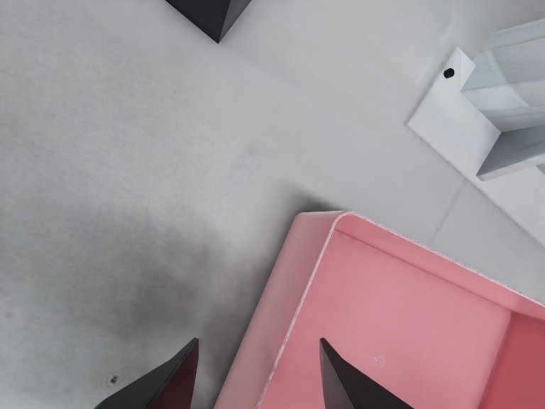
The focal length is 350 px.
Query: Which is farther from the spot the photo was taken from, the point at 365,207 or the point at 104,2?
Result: The point at 365,207.
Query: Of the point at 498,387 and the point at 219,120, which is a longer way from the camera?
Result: The point at 498,387.
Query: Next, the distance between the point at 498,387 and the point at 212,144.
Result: 42.4 centimetres.
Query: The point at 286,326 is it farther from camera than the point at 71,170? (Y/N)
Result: N.
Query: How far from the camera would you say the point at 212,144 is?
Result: 32.4 centimetres.
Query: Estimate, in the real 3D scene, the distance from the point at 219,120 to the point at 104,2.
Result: 13.5 centimetres.
